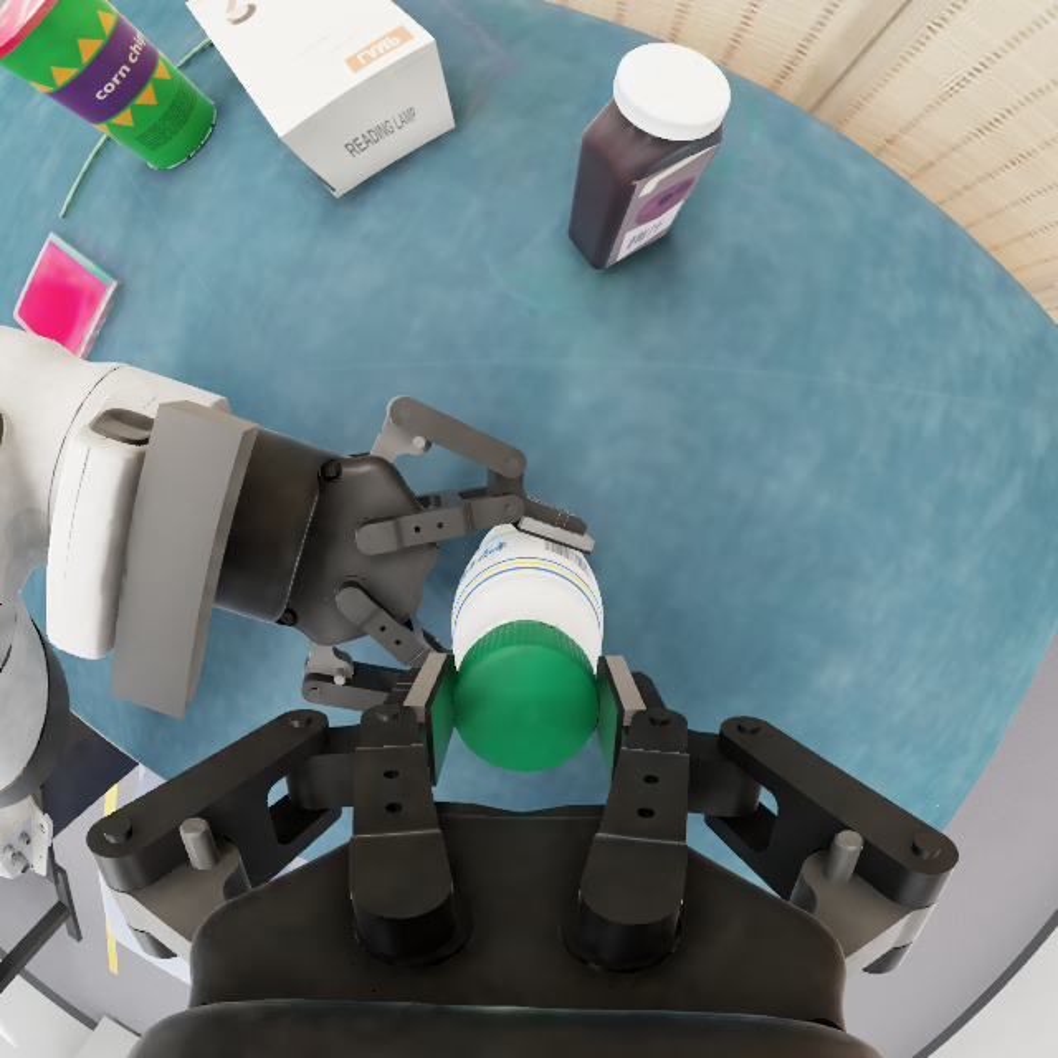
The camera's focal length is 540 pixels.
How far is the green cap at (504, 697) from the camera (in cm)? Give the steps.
Actual size ≈ 4.0 cm
Edge pixels: (451, 697), (600, 697)
Apparent size = 600 − 451 = 149 px
Depth = focal length × actual size / apparent size = 540 × 4.0 / 149 = 14.5 cm
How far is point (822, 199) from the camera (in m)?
0.30
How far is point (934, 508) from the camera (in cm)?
33.0
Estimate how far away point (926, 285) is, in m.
0.31
